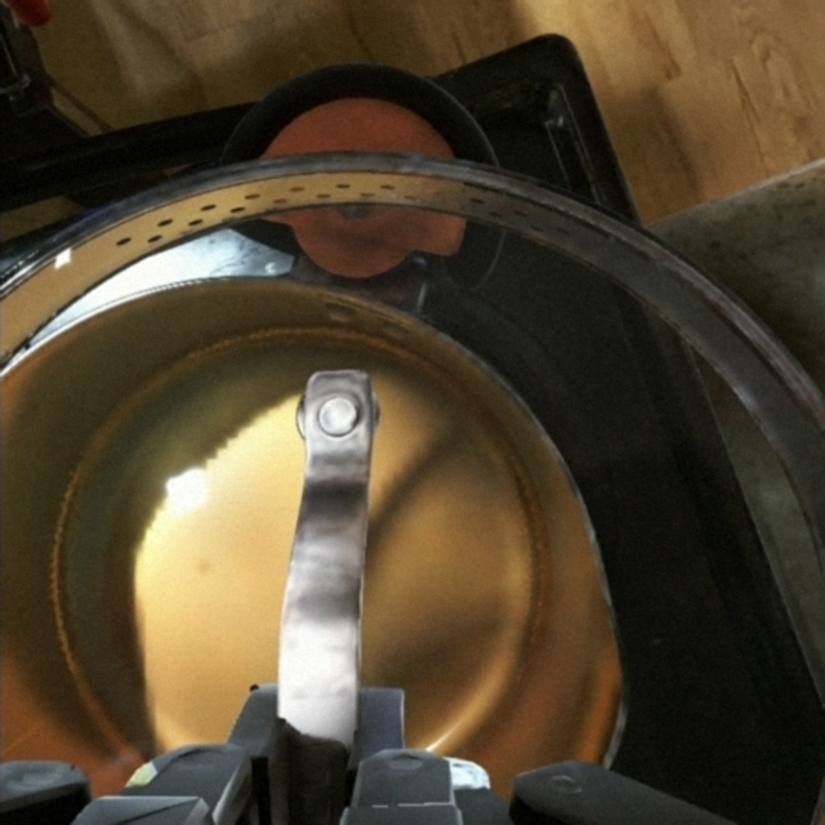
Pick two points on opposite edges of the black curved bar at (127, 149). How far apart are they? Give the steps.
Actual span ~ 2.7 cm
Edges: (122, 128), (134, 176)
Span in pixels = sqrt((134 - 122)**2 + (176 - 128)**2) = 49 px
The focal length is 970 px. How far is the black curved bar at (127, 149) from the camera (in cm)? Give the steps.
Depth = focal length * actual span / span in pixels = 970 * 2.7 / 49 = 53.4 cm
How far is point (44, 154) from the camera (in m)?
0.503
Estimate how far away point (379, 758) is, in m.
0.122
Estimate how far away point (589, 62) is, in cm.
133.3
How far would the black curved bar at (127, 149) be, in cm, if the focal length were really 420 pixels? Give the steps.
Depth = focal length * actual span / span in pixels = 420 * 2.7 / 49 = 23.1 cm
